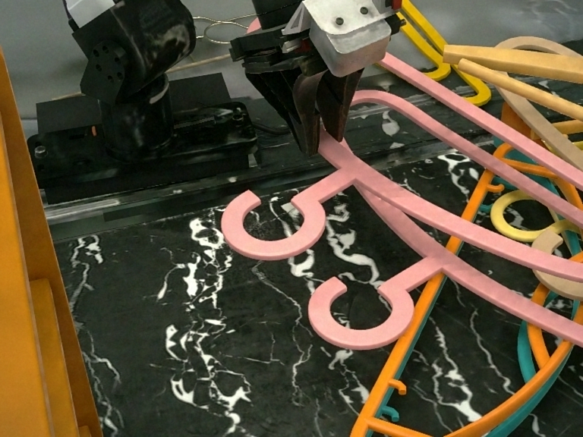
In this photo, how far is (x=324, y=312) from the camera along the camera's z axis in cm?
71.5

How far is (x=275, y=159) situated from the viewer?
37.32 inches

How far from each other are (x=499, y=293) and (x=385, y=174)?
22.7cm

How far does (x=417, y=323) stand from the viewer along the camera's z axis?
2.329 feet

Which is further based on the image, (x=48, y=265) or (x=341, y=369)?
(x=341, y=369)

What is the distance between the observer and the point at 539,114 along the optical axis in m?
0.84

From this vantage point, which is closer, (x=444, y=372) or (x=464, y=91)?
(x=444, y=372)

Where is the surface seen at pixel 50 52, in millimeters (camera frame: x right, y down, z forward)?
(-257, -177, 1112)

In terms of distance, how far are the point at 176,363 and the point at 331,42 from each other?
10.74 inches

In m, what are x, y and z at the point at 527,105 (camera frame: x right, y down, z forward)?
(0.194, -0.093, 0.852)

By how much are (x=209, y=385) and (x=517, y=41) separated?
1.363 ft

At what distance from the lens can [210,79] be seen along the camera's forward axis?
3.312 ft

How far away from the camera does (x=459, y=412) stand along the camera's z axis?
2.323 feet

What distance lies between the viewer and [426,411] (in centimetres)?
71.0

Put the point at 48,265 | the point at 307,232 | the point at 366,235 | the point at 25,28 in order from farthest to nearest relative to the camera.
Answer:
the point at 25,28 > the point at 366,235 > the point at 307,232 > the point at 48,265

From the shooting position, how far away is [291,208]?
0.89 metres

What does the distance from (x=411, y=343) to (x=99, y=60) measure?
0.34 m
